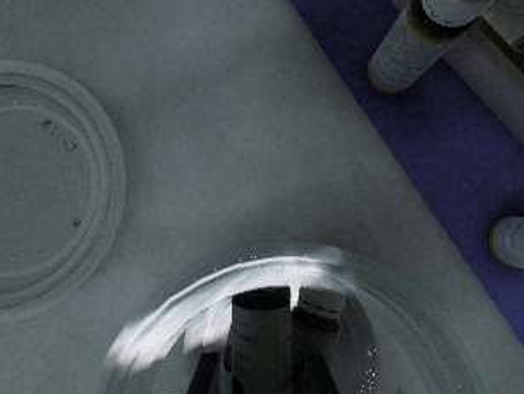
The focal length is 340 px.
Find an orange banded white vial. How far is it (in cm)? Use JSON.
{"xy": [430, 42], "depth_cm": 12.5}
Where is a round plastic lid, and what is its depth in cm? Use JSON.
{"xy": [47, 166], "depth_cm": 18.3}
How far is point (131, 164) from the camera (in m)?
0.184
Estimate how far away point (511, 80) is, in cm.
15.1
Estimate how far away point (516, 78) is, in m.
0.151
